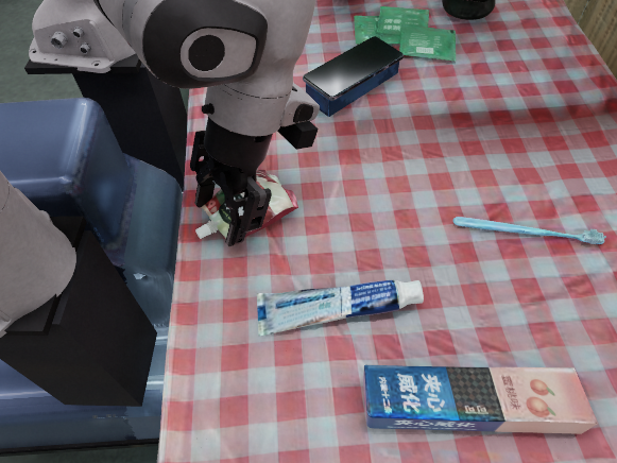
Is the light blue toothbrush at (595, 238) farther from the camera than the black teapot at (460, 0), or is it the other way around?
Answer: the black teapot
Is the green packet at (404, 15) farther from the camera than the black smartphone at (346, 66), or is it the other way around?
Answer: the green packet
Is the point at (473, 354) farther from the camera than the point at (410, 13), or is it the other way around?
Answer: the point at (410, 13)
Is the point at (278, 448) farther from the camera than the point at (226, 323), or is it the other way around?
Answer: the point at (226, 323)
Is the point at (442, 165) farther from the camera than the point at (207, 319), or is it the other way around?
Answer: the point at (442, 165)
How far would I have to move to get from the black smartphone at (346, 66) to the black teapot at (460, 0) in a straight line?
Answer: 29.5 centimeters
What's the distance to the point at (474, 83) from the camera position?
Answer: 83.8 centimeters
